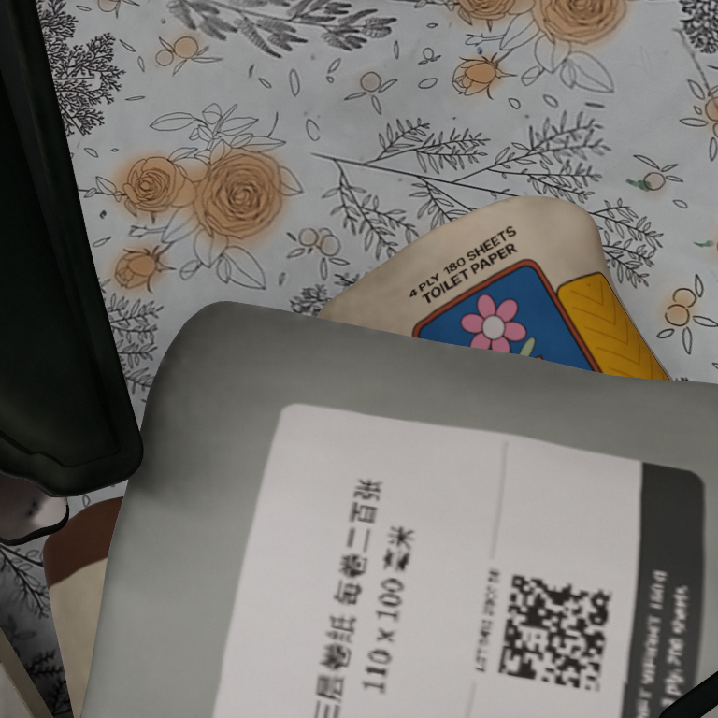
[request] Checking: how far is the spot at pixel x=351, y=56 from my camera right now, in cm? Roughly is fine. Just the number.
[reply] 56
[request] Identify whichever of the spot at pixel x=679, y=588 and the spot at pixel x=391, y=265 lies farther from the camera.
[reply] spot at pixel x=391, y=265
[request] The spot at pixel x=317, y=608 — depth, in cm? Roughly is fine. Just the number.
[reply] 19
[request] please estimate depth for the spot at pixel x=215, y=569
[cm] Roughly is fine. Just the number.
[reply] 19
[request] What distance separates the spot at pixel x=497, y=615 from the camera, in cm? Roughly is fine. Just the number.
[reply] 18
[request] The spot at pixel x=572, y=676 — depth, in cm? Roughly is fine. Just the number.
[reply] 18
